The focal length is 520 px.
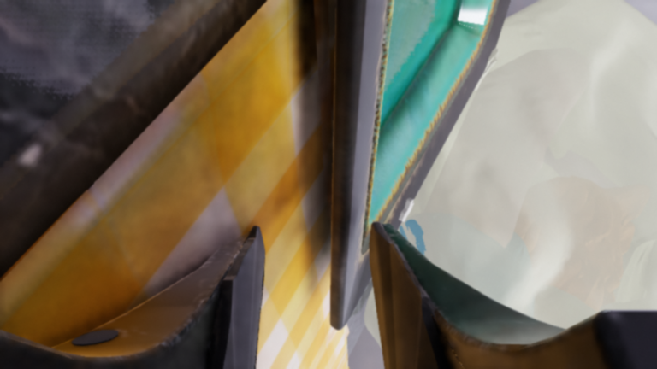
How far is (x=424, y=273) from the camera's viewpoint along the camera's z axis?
0.10 meters

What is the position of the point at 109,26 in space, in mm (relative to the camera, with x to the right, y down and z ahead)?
(-33, -24, 78)

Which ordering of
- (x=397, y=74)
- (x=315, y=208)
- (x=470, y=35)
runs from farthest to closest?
1. (x=470, y=35)
2. (x=397, y=74)
3. (x=315, y=208)

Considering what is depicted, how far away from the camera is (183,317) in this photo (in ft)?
0.27

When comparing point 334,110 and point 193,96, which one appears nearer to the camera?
point 193,96

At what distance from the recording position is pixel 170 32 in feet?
0.29

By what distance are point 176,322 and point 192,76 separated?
0.05 meters

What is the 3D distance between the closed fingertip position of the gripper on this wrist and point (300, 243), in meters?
0.04

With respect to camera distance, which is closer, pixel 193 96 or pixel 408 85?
pixel 193 96

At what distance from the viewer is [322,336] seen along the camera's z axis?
11.24 inches

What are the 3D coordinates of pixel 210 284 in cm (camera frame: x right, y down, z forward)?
(-2.2, 1.9, 9.7)

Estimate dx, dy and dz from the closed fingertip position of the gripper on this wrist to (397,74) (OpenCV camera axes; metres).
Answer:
(0.031, -0.054, 0.069)

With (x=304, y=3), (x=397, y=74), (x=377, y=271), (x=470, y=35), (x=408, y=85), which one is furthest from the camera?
(x=470, y=35)

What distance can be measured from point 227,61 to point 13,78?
0.116 ft

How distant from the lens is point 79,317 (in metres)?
0.09

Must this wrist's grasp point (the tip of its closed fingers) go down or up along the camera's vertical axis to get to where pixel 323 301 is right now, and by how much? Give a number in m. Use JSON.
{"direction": "down", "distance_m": 0.048}

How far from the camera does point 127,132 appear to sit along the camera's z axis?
0.296 feet

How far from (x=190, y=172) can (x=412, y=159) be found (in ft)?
0.49

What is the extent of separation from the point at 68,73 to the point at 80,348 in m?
0.04

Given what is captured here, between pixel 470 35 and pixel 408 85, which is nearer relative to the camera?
pixel 408 85

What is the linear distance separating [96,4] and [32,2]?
0.01 metres

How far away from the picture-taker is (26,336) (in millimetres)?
76

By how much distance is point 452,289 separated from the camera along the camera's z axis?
0.09m

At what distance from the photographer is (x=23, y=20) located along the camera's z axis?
65 millimetres

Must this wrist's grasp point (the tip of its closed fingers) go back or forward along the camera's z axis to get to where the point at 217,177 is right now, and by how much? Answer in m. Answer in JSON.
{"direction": "back", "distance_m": 0.036}

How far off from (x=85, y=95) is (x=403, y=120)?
170 millimetres

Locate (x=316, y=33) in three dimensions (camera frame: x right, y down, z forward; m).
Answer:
(-0.003, -0.038, 0.130)
